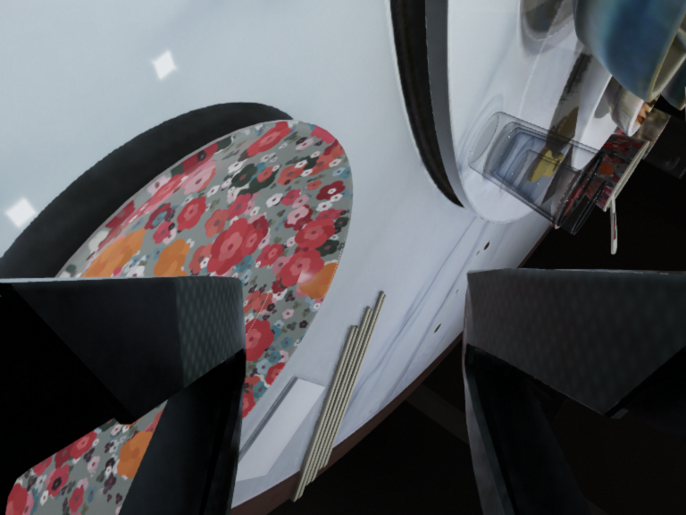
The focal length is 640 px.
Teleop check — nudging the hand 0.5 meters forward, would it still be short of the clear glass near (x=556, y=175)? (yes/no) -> no
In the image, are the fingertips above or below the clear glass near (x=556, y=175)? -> below
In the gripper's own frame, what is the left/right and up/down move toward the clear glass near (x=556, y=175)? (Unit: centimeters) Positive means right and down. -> [+13.0, +4.2]
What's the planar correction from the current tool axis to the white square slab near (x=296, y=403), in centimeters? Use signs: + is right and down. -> [-3.9, +23.7]
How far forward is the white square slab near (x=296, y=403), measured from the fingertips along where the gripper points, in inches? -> 14.5
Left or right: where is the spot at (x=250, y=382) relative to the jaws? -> left
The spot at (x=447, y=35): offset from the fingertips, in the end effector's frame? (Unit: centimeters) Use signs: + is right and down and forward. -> [+4.6, -3.9, +23.4]
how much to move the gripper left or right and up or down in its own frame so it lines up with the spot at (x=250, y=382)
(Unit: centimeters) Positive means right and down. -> [-5.5, +14.8]
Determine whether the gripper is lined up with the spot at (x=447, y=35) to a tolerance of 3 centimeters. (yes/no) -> no
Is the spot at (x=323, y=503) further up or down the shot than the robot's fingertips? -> down
